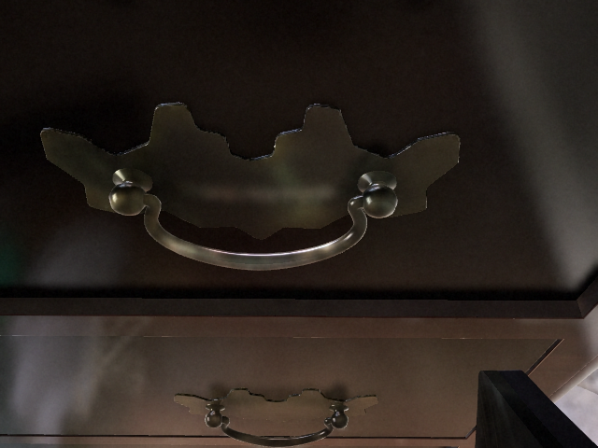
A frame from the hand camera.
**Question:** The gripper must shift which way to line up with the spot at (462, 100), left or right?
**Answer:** right

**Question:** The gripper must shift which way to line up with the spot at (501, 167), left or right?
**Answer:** right

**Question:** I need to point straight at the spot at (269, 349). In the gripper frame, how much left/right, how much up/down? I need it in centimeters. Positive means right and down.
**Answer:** [-0.1, 3.1]

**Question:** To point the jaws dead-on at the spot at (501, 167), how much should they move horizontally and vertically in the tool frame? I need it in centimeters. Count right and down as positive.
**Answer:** [6.1, -4.3]

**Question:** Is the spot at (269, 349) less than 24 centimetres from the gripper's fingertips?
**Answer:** yes

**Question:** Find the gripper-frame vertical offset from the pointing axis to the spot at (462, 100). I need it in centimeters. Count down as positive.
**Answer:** -5.8

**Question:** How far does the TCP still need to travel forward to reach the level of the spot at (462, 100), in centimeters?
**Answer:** 1.7

